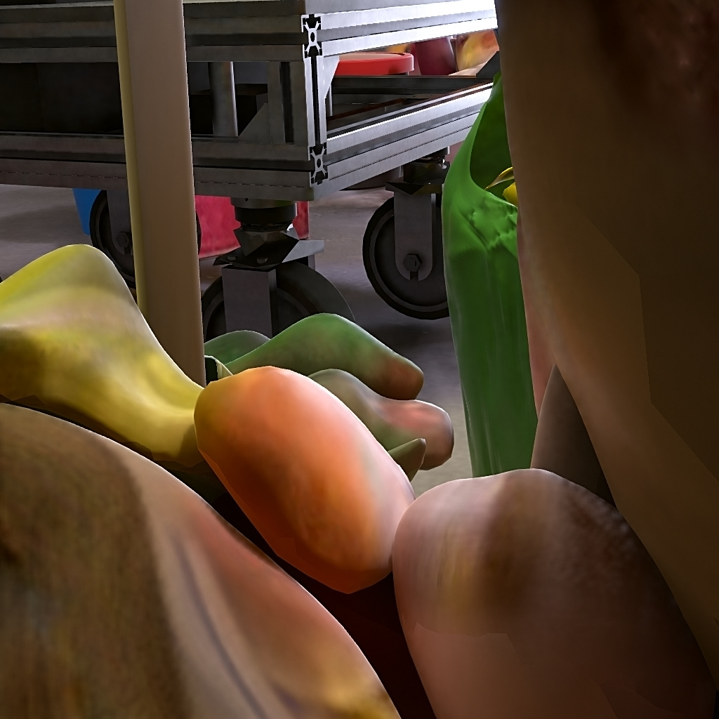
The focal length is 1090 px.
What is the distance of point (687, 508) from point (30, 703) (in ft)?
0.381

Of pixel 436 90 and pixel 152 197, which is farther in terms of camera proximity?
pixel 436 90

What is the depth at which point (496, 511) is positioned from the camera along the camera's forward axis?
0.246 m

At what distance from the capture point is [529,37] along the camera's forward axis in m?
0.204

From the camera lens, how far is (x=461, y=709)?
0.248 metres

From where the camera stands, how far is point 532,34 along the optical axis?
20.3 centimetres

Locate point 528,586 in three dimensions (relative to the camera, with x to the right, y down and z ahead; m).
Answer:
(0.036, 0.048, 0.231)

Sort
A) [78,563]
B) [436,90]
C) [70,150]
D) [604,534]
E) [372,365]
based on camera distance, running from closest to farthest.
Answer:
[78,563] < [604,534] < [372,365] < [70,150] < [436,90]

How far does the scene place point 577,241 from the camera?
7.58 inches

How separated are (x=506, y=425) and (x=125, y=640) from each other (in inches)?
22.21

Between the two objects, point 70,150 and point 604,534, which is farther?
point 70,150

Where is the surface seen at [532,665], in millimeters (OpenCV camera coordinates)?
(37, 65, 230)

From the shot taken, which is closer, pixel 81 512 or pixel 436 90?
pixel 81 512

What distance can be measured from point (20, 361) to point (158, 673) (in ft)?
0.318

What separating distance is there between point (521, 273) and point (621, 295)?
3.71 inches

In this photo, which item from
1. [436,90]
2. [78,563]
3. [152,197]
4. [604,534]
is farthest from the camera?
[436,90]

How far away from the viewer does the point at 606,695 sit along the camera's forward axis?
0.224 metres

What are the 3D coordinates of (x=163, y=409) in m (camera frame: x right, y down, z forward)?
(-0.052, 0.013, 0.288)

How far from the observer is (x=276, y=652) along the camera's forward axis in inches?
9.42

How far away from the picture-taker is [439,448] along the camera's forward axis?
16.82 inches

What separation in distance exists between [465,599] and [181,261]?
5.50 inches

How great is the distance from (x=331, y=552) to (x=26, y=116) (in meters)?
0.729

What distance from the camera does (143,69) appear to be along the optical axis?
1.000ft
